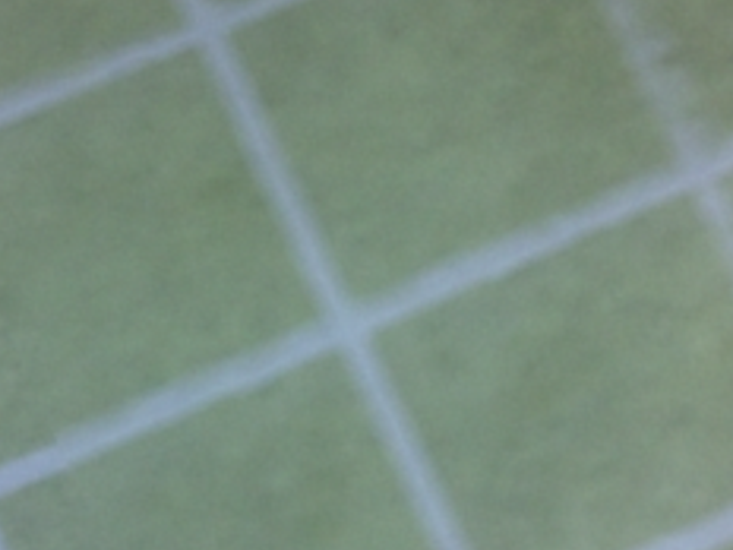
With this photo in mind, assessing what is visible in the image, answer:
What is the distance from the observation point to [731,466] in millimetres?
234

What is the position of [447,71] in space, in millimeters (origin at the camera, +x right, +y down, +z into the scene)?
(9, -24, 237)

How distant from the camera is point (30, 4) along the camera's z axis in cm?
23.0

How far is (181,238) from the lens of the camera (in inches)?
8.97

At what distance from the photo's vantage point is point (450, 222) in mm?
233

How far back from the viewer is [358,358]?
0.229 m

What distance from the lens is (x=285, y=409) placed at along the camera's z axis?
0.743 feet

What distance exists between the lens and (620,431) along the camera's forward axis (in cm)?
23.2

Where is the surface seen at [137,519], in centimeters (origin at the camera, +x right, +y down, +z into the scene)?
(-2.6, 2.8, 22.1)

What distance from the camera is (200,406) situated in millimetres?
225

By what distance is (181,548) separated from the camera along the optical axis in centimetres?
22.1
